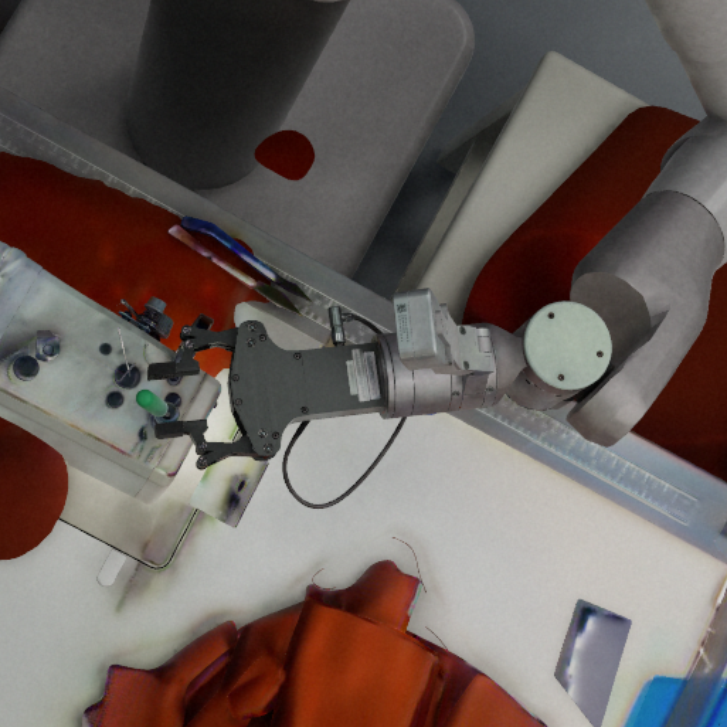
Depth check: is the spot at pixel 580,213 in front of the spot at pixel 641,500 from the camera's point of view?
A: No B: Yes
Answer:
A
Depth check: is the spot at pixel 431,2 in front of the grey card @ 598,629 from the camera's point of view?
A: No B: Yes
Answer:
A
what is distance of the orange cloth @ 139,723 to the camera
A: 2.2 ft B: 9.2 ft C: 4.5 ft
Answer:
C
